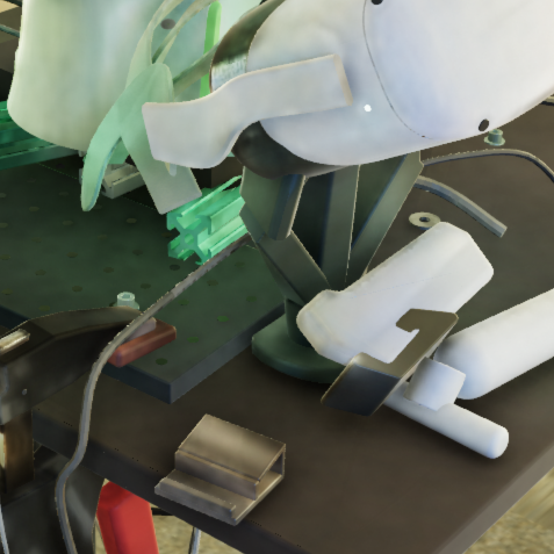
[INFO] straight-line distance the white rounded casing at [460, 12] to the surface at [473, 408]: 216 mm.
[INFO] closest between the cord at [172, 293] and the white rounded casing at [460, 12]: The white rounded casing.
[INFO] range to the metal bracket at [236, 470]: 697 mm.
